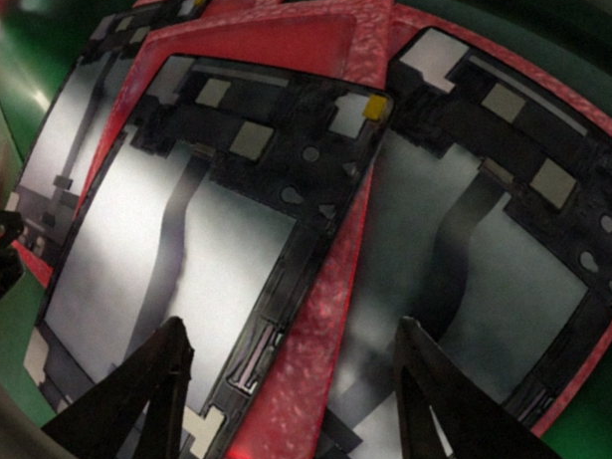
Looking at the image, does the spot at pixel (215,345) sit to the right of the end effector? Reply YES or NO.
NO
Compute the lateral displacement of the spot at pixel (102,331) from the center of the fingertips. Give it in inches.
4.2 to the left
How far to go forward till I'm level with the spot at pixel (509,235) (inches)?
1.6
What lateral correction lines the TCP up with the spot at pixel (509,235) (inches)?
3.6 to the right
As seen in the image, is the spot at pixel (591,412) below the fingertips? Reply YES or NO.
YES
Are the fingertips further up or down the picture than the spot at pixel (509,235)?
down
